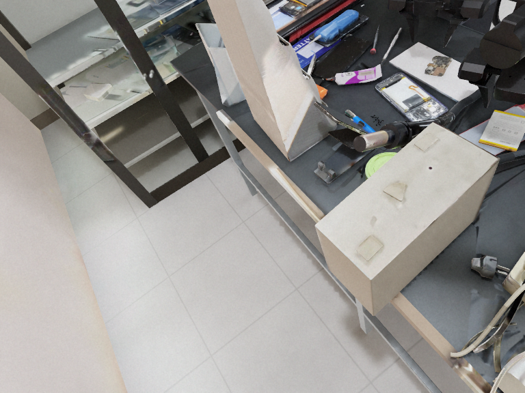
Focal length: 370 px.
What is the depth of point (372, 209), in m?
0.512
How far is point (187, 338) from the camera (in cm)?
143.4
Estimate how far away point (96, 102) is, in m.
1.555
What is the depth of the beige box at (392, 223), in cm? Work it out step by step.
Actual size ≈ 27.9 cm
Edges: (337, 277), (476, 144)
Size in the image = √((476 - 337)² + (277 - 144)²) = 192 px
Depth = focal length × actual size / size in the image = 370 × 27.9 / 192 = 53.8 cm
